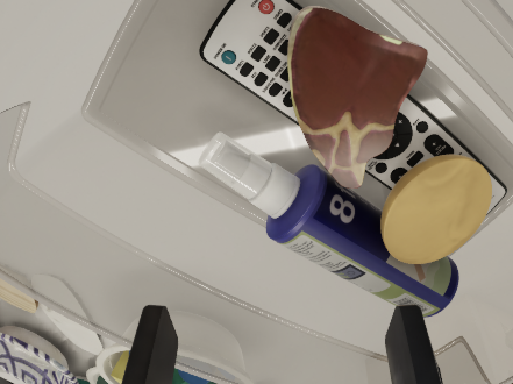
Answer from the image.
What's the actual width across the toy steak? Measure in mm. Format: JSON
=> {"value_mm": 57}
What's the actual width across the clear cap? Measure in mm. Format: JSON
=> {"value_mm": 22}
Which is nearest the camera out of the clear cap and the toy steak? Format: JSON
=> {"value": "toy steak"}
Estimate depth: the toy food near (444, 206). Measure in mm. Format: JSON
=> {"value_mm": 201}
